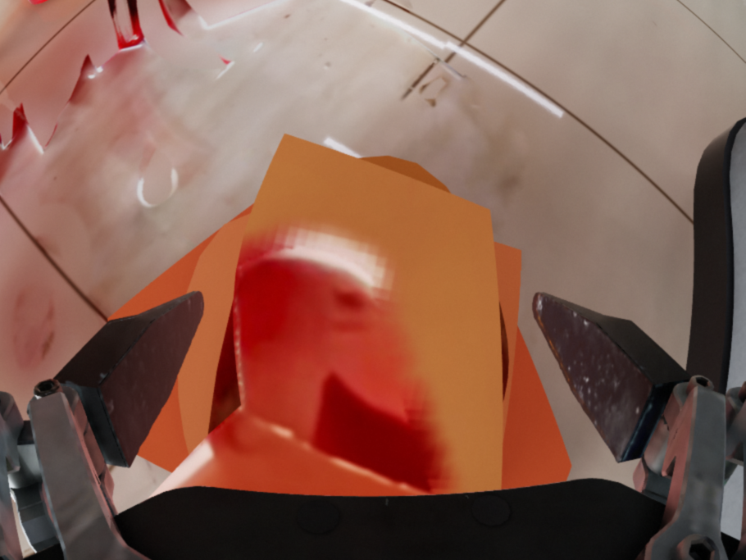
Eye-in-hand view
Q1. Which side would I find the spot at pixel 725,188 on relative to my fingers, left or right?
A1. Right

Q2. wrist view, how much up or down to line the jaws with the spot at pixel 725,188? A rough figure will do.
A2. Up: 3cm

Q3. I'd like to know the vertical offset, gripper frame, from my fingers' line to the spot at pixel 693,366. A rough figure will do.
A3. Down: 10cm

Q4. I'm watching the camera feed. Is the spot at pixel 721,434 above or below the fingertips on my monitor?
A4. Below

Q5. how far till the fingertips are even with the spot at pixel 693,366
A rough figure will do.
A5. About 8cm

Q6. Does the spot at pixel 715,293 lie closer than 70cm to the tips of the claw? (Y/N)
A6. Y

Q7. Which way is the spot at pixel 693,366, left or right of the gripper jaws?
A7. Right

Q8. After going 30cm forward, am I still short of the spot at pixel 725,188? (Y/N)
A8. N

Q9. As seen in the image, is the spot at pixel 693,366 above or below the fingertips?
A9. Below

